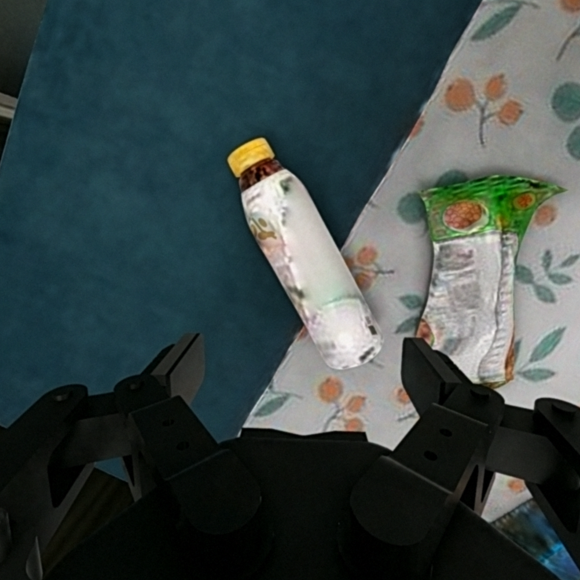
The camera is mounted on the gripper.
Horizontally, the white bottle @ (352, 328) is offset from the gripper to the right.
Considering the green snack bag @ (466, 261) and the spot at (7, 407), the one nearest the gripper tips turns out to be the green snack bag.
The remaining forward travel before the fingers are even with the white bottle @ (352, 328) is 134 mm.
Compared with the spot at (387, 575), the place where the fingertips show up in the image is higher.
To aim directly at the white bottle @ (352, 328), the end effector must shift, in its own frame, down.
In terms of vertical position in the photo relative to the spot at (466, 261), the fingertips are further down.
